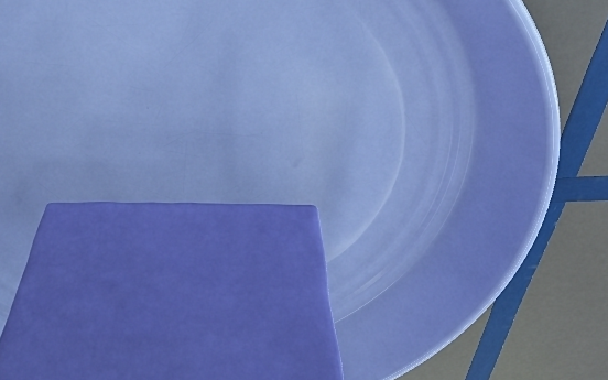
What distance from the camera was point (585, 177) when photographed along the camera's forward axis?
0.223 m

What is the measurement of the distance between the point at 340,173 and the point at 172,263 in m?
0.087

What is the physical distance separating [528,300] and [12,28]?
21.0 cm

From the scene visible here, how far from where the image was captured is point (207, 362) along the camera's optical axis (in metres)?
0.110

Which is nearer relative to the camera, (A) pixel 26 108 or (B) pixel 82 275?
(B) pixel 82 275

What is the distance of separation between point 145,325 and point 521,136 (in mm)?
110

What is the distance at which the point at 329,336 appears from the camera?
11.7 centimetres

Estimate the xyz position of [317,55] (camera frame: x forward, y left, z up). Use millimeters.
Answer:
(173, -3, 36)

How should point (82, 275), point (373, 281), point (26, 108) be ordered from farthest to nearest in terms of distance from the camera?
point (373, 281)
point (26, 108)
point (82, 275)

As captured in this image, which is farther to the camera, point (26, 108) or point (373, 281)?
point (373, 281)

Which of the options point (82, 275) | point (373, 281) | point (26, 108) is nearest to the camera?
point (82, 275)

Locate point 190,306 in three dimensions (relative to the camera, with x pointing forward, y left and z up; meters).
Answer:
(0.118, 0.021, -0.021)

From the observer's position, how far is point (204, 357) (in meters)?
0.110

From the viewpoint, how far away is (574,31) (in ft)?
0.606

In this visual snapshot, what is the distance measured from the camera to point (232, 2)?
159 millimetres

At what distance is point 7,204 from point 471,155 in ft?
0.464

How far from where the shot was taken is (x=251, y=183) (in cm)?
19.7

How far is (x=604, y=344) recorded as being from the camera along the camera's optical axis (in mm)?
290

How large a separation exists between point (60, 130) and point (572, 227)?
0.176 metres

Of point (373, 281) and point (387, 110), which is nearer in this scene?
point (387, 110)

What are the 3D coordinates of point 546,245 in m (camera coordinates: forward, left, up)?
(0.243, -0.085, -0.019)

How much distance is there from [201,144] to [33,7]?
60 millimetres

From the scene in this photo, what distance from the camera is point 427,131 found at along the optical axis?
0.194 m
